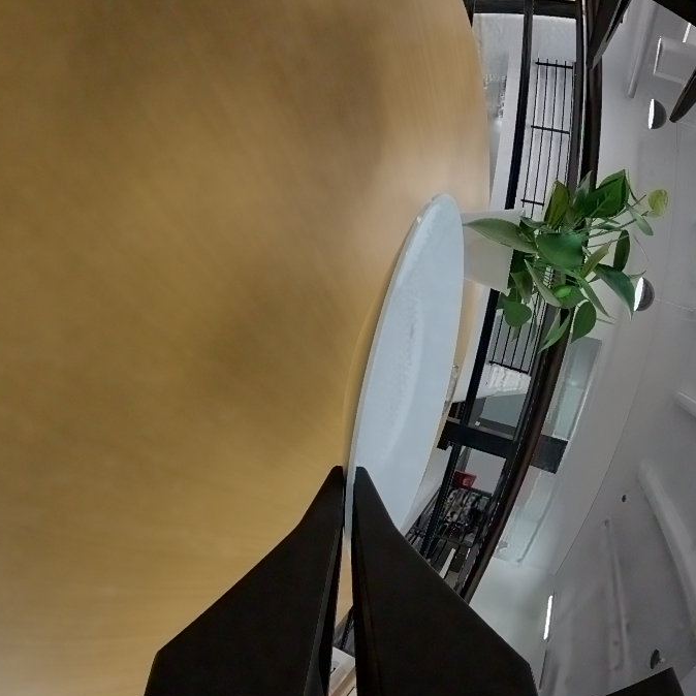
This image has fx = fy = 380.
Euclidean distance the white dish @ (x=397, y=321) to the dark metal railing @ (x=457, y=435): 97 cm
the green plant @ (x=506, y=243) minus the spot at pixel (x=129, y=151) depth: 21 cm
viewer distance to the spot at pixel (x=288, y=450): 29 cm
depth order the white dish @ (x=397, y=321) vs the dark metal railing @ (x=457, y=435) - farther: the dark metal railing
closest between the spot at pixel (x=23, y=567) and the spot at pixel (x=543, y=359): the spot at pixel (x=23, y=567)
